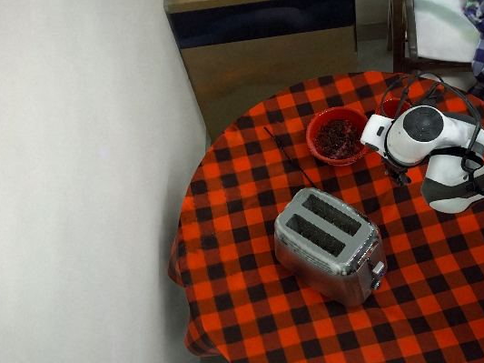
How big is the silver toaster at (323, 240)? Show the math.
True span ≈ 27.3 cm
Edges: (282, 211), (381, 282)
Span in the image = √((381 − 282)² + (282 − 211)²) = 122 px
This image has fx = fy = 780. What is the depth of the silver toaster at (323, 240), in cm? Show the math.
Depth = focal length × true span ÷ span in the image = 780 × 27.3 ÷ 122 = 174.5 cm
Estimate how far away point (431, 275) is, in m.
1.77
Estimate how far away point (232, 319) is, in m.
1.80
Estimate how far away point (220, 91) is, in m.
2.66
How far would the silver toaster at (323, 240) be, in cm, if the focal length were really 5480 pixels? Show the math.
Depth = focal length × true span ÷ span in the image = 5480 × 27.3 ÷ 122 = 1226.3 cm
